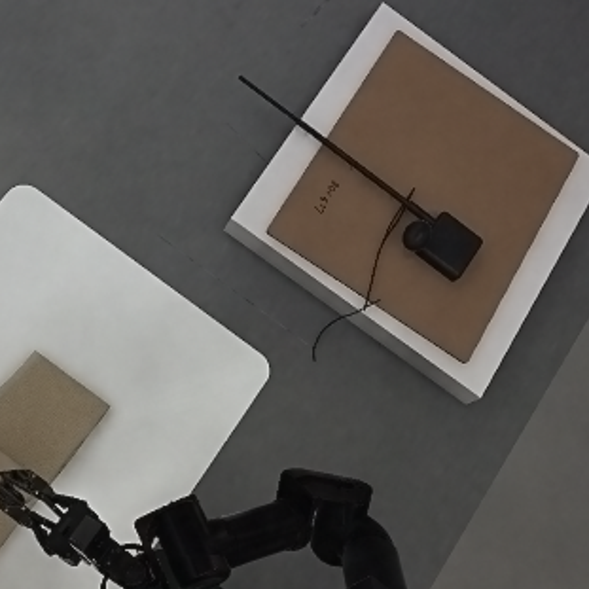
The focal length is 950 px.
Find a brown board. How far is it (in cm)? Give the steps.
Position in the image: (487, 165)
Endpoints: (330, 130), (524, 257)
Size in the image = sqrt((524 - 330)**2 + (257 - 130)**2) = 232 px
True size ~ 67.7 cm
Distance = focal length * true size / size in the image = 950 * 67.7 / 232 = 277.2 cm
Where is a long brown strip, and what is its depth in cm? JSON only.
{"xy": [10, 434], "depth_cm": 162.9}
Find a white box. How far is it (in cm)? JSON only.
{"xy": [487, 355], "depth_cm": 269.5}
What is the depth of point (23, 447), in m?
1.63
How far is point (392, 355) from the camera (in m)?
2.74
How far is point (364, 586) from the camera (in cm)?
121.9
